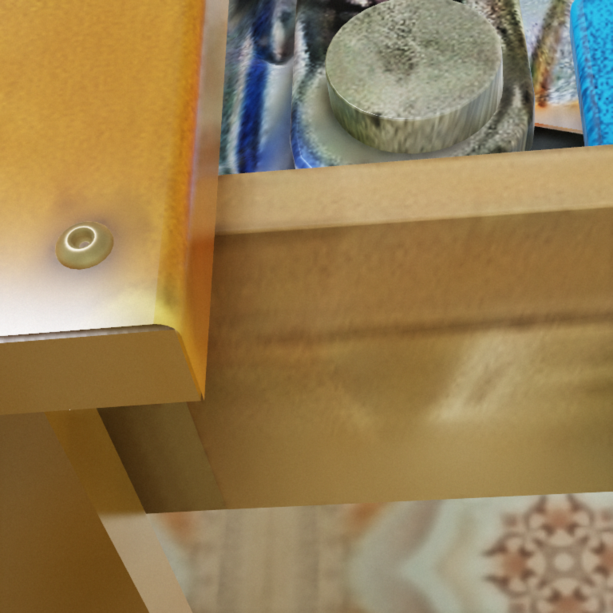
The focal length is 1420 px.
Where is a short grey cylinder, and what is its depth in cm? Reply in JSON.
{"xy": [412, 56], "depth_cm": 34.1}
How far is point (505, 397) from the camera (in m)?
0.284
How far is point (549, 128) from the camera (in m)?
0.370
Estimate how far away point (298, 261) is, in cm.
25.1
